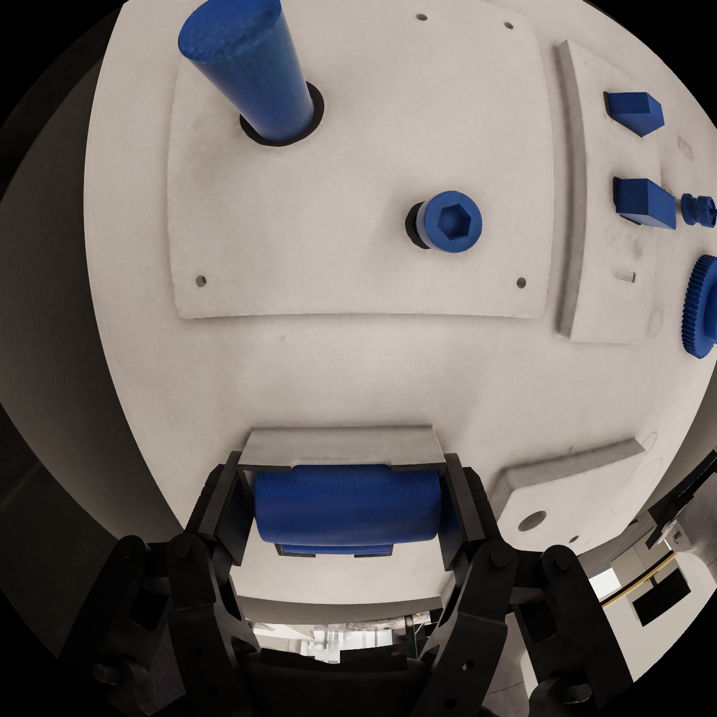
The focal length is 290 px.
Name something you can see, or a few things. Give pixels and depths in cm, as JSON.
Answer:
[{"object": "blue irregular block", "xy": [648, 198], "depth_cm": 4.8}, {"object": "small blue cylinder", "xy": [446, 218], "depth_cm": 5.5}, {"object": "blue short rod", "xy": [271, 77], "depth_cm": 3.0}]

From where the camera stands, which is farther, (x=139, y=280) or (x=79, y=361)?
(x=79, y=361)

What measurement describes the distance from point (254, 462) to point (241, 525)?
0.02 meters

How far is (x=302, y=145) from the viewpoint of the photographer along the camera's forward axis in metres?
0.06

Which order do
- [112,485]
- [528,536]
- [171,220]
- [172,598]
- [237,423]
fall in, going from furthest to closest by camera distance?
[112,485] > [528,536] > [237,423] > [171,220] > [172,598]

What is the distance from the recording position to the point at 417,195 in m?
0.07

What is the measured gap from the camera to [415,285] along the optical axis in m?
0.07

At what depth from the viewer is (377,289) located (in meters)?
0.07

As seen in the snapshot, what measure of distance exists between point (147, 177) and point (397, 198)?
0.08 m

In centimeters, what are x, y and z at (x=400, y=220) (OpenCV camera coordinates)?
(1.0, -3.4, 6.7)

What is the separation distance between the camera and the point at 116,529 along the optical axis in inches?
8.24

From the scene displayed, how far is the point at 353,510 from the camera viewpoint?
7.9 centimetres

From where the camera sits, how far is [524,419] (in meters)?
0.10

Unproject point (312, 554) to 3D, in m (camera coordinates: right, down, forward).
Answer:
(-0.022, 0.094, 0.117)

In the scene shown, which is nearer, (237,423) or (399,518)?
(399,518)

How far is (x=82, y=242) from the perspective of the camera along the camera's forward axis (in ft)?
0.29

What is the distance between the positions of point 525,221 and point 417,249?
0.03 meters

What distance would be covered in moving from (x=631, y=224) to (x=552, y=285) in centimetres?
4.4
